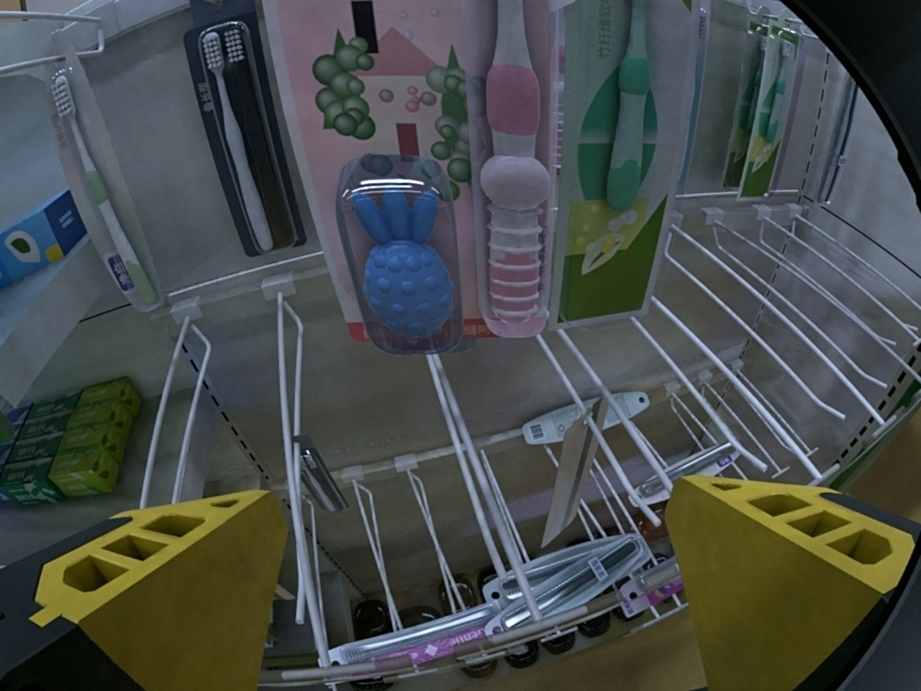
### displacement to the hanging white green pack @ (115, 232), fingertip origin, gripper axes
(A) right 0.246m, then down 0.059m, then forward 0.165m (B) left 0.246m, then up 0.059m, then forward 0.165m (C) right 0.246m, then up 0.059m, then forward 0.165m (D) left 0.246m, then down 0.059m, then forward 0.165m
(B)

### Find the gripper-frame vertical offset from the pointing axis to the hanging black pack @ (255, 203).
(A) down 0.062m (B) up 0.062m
(B)

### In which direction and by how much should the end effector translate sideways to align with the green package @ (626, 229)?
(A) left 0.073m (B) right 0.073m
(B)

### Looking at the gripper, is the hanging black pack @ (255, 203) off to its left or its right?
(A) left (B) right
(A)

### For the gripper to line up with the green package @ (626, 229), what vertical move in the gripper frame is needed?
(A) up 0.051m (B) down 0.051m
(A)

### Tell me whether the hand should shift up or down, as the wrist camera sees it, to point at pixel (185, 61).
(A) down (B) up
(B)

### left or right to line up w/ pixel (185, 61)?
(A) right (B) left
(B)

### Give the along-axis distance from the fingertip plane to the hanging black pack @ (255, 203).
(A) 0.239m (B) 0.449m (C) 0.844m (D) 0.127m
(A)

